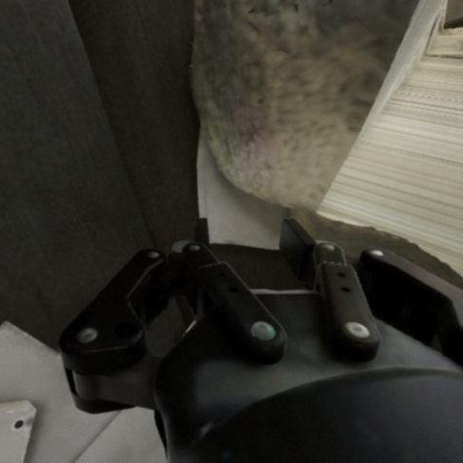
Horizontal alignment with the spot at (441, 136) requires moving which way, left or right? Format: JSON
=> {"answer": "right"}
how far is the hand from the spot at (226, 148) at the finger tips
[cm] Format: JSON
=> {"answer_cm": 9.2}
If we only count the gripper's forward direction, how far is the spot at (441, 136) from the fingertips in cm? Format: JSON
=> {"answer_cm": 14.0}
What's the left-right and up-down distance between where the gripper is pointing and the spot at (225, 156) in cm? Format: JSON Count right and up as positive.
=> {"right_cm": -0.3, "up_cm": 3.3}
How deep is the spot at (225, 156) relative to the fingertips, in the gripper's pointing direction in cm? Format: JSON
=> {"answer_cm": 8.3}
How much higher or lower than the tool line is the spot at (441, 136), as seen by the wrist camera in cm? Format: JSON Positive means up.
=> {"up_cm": 4.5}
